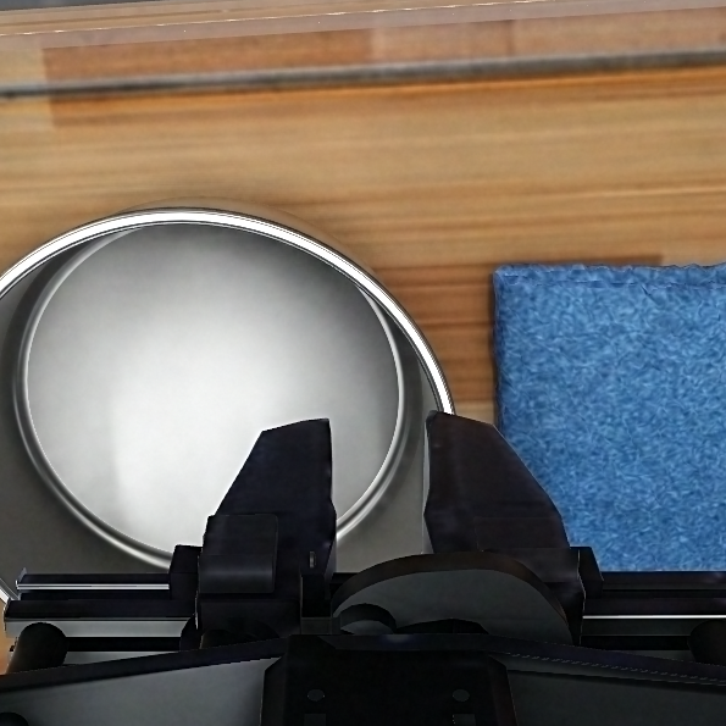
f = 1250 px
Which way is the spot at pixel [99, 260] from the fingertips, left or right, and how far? left by 0.055 m
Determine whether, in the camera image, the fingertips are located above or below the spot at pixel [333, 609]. above
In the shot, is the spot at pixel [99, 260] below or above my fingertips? above
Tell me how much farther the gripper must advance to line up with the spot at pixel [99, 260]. 0.052 m
